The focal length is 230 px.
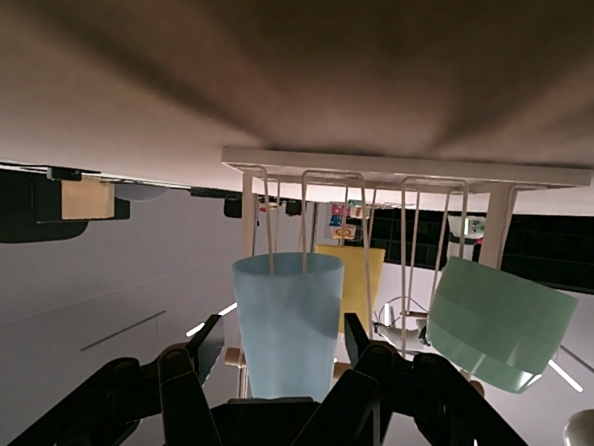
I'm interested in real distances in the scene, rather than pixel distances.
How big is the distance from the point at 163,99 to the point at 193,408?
4.01 inches

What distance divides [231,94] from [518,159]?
0.151 meters

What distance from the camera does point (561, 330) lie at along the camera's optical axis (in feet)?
0.408

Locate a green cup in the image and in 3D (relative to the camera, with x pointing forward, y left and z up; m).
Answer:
[485,324], at (0.131, -0.107, -0.057)

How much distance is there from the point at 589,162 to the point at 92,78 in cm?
22.2

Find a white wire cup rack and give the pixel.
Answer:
(493, 245)

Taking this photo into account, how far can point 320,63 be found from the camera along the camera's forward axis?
55 millimetres

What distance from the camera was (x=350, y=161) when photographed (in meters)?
0.144

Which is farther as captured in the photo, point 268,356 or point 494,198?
point 494,198

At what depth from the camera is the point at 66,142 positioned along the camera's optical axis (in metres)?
0.180

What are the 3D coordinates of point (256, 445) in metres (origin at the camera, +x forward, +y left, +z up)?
(0.064, 0.011, -0.061)

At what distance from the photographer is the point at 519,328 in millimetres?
124

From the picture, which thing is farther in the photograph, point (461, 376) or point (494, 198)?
point (494, 198)

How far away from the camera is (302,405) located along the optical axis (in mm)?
76

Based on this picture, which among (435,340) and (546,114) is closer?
(546,114)

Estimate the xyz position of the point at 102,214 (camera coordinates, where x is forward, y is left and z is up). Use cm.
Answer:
(91.7, 77.4, 3.5)

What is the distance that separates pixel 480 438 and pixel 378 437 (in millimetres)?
32

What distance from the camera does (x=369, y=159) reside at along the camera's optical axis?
0.143m

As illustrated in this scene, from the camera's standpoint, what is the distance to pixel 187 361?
0.316 feet
